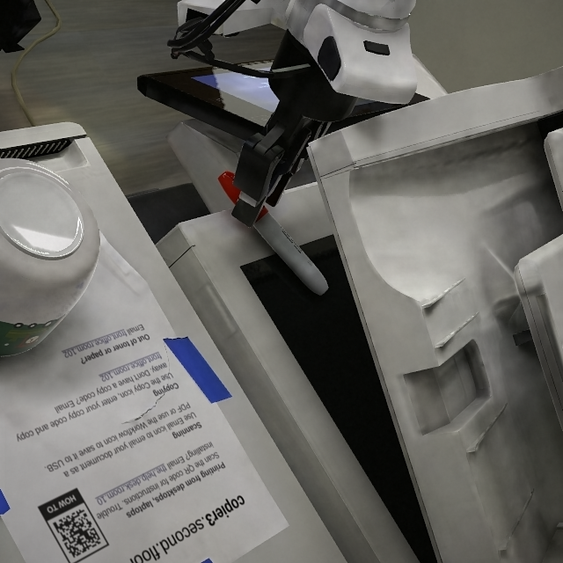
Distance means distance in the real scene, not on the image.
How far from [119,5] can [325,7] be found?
2027 mm

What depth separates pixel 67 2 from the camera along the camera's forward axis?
258.7cm

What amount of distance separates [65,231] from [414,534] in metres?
0.39

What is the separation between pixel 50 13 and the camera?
8.294ft

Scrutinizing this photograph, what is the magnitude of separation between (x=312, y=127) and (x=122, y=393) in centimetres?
27.4

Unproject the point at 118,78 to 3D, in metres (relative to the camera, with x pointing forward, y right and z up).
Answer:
(2.564, -0.385, 0.478)

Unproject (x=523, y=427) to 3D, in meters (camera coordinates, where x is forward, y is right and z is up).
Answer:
(0.924, 0.206, -0.124)

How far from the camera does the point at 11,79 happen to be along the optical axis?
2.33 meters

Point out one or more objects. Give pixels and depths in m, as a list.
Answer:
- red marker (270, 231): 0.950 m

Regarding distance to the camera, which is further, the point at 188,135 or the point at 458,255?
the point at 188,135

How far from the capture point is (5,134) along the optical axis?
0.87 meters

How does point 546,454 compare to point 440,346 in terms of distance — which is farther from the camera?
point 546,454

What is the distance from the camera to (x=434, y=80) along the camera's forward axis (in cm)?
135.9

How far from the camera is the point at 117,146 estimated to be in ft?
8.02

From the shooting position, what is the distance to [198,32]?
2.273ft

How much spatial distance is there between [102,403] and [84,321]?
0.220 feet

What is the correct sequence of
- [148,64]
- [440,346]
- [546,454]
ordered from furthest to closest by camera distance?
[148,64]
[546,454]
[440,346]

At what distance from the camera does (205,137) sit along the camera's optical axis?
105.9 centimetres
